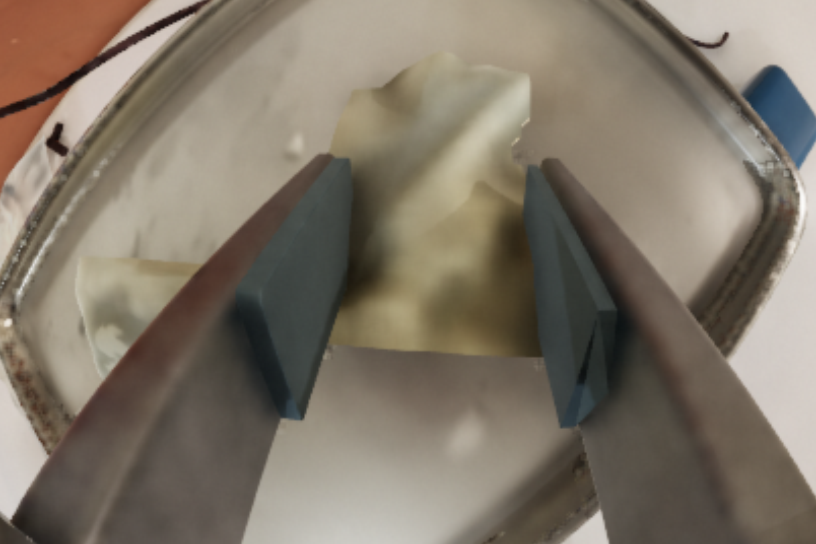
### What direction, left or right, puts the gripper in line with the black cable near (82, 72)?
left

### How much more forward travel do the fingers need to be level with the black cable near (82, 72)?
approx. 0.055 metres

